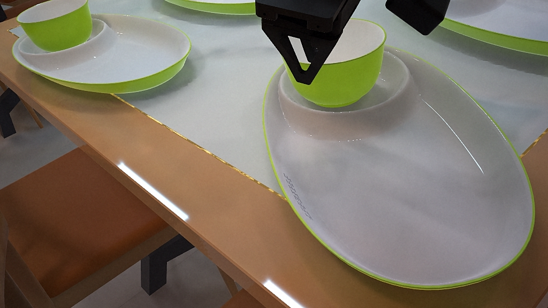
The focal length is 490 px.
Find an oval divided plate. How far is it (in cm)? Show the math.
Pixel: (450, 200)
Endpoints: (282, 191), (515, 149)
Apparent size = sqrt((515 - 282)^2 + (191 - 149)^2) = 237 px
Real size: about 18.9 cm
Distance from the camera = focal length * real size / apparent size = 490 * 18.9 / 237 = 39.1 cm
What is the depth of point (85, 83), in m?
0.619
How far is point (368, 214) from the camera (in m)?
0.390
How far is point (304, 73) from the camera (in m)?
0.454
